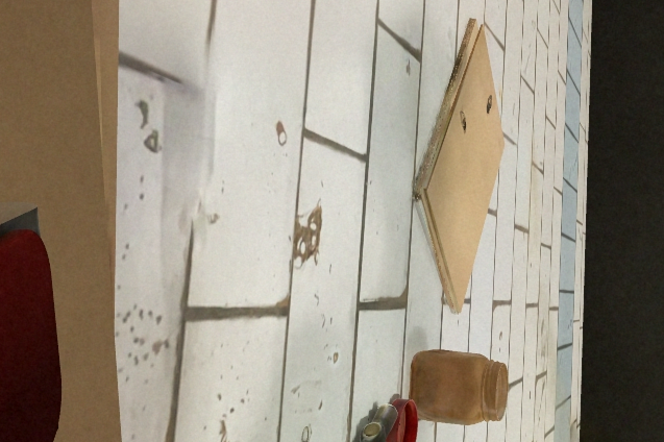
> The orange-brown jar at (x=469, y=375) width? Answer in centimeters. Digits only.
7.4
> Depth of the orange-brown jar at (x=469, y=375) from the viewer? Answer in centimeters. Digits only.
80.8
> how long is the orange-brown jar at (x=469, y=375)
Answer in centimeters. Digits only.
11.2
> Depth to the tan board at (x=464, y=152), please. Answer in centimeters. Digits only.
98.3
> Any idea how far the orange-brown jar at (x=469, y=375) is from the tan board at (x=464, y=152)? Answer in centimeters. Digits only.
29.3
